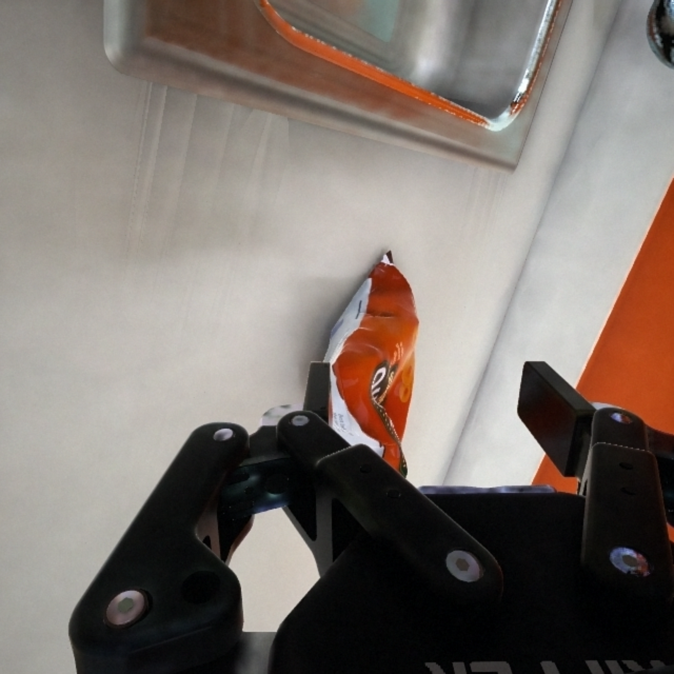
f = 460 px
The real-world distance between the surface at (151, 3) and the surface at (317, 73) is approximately 8.0 centimetres.
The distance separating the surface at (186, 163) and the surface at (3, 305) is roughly 8.2 centimetres.
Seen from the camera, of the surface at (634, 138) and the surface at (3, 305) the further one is the surface at (634, 138).
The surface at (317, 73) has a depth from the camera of 20.8 centimetres.
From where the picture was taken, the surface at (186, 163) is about 18.1 centimetres away.
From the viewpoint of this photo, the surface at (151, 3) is 14.8 centimetres away.
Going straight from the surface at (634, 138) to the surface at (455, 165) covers 25.5 centimetres.
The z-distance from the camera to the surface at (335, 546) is 9.9 centimetres.
